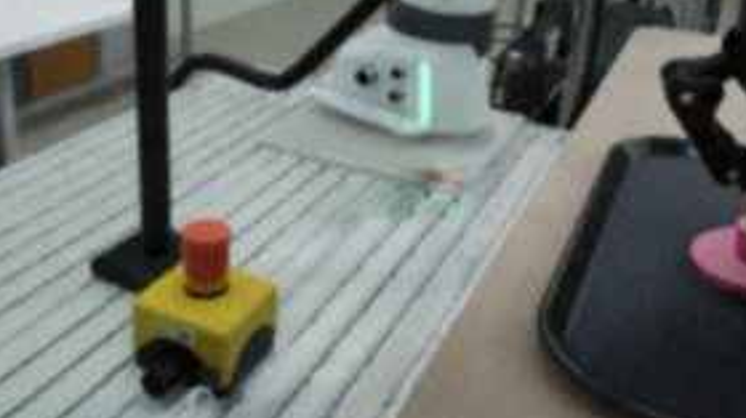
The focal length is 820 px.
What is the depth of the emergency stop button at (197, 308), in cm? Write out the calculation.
Actual size ≈ 9.9 cm
Opposite edges: (131, 308), (276, 308)
Size in the image = 276 - 131 = 145 px
Depth = focal length × actual size / size in the image = 820 × 9.9 / 145 = 56.0 cm
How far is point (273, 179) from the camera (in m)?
0.86
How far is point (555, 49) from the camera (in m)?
2.13
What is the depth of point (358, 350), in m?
0.60
